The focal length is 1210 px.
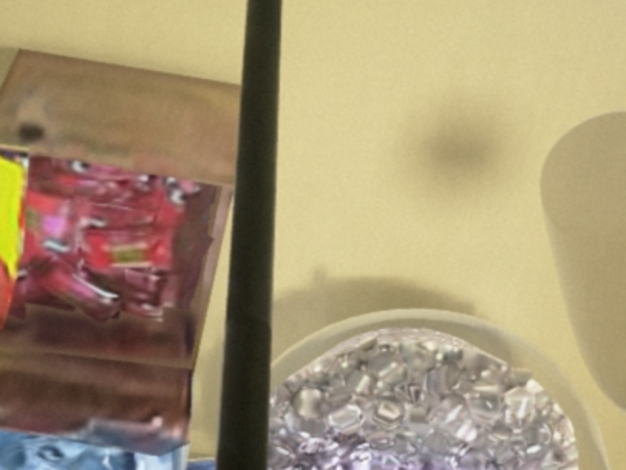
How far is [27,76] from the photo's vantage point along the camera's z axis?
49.6 cm

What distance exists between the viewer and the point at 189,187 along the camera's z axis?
0.488 meters

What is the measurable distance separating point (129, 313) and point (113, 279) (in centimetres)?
2.5

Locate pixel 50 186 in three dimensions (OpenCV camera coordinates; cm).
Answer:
(-10.7, -2.0, 49.0)

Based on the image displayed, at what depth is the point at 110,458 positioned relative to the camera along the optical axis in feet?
1.865

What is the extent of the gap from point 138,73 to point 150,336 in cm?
11.6

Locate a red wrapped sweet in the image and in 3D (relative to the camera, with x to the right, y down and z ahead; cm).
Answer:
(50, 272), at (-11.2, 1.6, 51.6)

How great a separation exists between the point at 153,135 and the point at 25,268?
0.285 ft

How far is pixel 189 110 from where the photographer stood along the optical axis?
1.629 feet

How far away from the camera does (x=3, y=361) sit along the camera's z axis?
506mm

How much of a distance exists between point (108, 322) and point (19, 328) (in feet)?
0.128

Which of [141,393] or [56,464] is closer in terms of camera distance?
[141,393]

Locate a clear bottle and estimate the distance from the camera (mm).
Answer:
(614,226), 458 mm

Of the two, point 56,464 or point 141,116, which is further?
point 56,464

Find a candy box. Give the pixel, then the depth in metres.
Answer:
(50, 368), 0.506 metres

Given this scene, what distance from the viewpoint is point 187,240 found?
0.511 m

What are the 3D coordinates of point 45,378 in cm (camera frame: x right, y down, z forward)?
(-11.1, 5.9, 50.2)

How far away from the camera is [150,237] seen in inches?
19.89

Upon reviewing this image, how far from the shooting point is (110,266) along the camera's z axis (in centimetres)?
52.0
